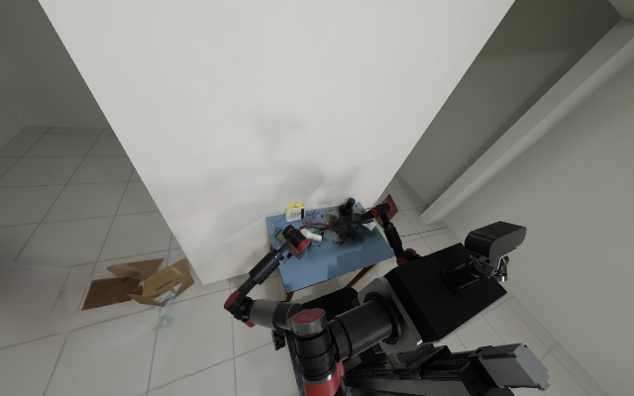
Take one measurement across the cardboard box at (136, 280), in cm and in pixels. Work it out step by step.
Real size ≈ 26.9 cm
Edges: (136, 262), (138, 302)
Size in pixels = √((138 - 136)² + (302 - 262)²) = 40 px
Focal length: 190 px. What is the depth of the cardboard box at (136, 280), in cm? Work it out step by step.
Distance = focal length × real size / size in pixels = 190 × 26.9 / 40 = 127.8 cm
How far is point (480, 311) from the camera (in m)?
0.445
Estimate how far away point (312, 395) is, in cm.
35.3
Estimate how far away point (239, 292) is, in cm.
59.6
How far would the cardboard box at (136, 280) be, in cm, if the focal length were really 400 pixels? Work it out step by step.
Distance = focal length × real size / size in pixels = 400 × 26.9 / 40 = 269.0 cm
